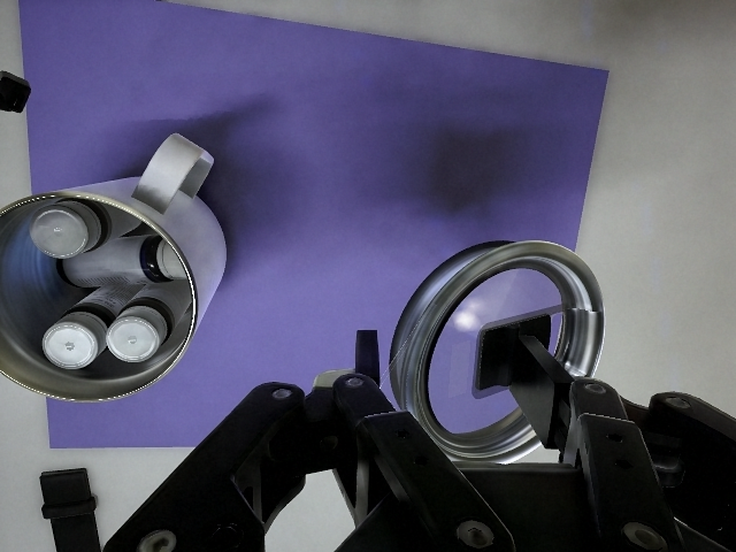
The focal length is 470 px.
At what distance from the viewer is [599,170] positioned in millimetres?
311

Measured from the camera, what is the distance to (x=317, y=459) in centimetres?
11.9

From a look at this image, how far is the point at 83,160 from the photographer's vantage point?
0.839 feet

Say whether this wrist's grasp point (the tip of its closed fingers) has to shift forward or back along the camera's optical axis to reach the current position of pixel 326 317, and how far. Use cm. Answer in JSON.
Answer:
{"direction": "forward", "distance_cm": 12.9}

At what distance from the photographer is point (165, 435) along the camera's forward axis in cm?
30.4

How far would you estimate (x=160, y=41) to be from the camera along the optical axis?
0.812 feet

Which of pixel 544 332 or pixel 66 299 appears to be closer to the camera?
pixel 544 332

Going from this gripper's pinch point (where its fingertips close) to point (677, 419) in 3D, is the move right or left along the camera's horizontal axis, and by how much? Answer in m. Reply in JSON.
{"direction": "right", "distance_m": 0.048}

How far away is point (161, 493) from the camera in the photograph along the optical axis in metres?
0.082

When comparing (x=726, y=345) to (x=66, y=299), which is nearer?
(x=66, y=299)

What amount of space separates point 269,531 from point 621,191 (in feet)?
1.120

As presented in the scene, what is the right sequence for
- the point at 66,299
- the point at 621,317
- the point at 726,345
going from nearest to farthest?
1. the point at 66,299
2. the point at 621,317
3. the point at 726,345

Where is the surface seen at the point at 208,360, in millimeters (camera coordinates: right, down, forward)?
(-100, 53, 296)

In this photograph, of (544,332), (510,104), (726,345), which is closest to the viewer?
(544,332)

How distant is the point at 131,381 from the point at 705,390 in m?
0.409

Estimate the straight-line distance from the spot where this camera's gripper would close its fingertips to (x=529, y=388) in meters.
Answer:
0.033

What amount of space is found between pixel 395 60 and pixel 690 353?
12.18 inches

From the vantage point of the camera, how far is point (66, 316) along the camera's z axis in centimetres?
19.8

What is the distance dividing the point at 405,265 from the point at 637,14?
0.684 feet

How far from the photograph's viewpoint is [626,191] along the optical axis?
12.52 inches

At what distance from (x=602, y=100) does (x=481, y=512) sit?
295 mm

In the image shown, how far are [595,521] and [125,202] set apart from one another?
0.174 metres

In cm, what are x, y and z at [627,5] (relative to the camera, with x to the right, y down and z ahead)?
(15.7, -16.4, 28.6)

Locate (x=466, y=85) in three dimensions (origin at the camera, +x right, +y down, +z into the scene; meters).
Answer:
(0.058, -0.113, 0.280)

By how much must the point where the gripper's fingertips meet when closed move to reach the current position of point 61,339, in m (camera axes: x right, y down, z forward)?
(-0.152, -0.003, 0.019)

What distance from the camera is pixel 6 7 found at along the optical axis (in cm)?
23.5

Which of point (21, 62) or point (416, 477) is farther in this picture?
point (21, 62)
